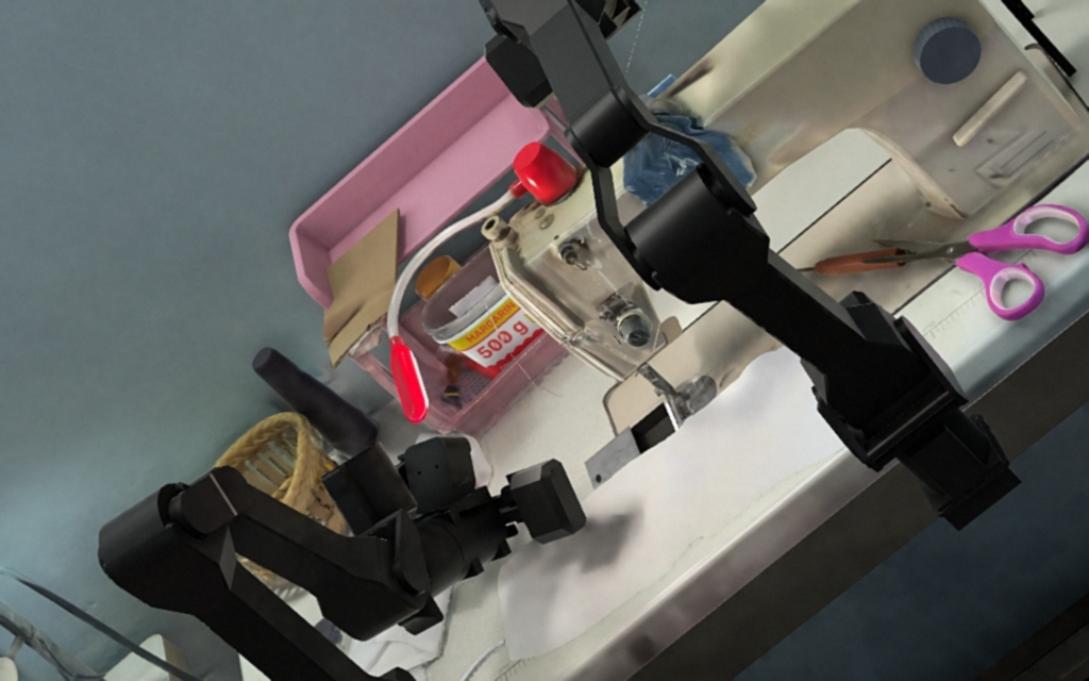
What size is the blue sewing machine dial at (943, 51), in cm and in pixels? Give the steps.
True size ≈ 4.9 cm
Edge pixels: (919, 68), (974, 31)
Apparent size = √((974 - 919)² + (68 - 31)²) = 66 px
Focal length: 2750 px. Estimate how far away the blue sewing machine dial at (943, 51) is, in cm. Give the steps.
Distance = focal length · true size / apparent size = 2750 · 4.9 / 66 = 204.2 cm
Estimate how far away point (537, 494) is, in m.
2.22
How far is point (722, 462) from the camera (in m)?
2.22
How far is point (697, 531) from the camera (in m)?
2.19
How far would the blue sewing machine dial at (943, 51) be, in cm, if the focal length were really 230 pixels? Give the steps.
Distance = focal length · true size / apparent size = 230 · 4.9 / 66 = 17.1 cm
